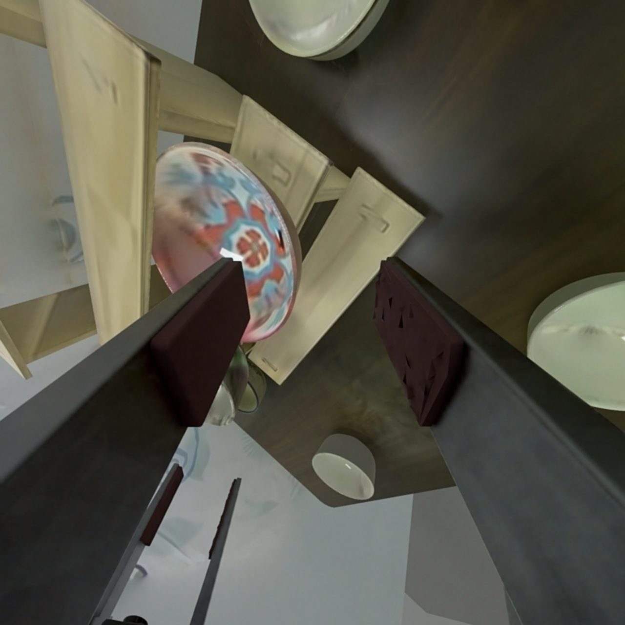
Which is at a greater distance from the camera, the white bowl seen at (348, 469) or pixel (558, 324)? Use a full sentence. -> Looking at the white bowl seen at (348, 469) and pixel (558, 324), the one further back is the white bowl seen at (348, 469).
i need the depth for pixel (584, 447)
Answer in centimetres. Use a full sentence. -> Pixel (584, 447) appears at a camera distance of 2.1 cm.
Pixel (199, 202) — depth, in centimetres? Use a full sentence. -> Pixel (199, 202) has a depth from the camera of 16.2 cm.
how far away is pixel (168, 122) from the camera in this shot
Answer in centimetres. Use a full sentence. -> Pixel (168, 122) has a depth from the camera of 11.8 cm.
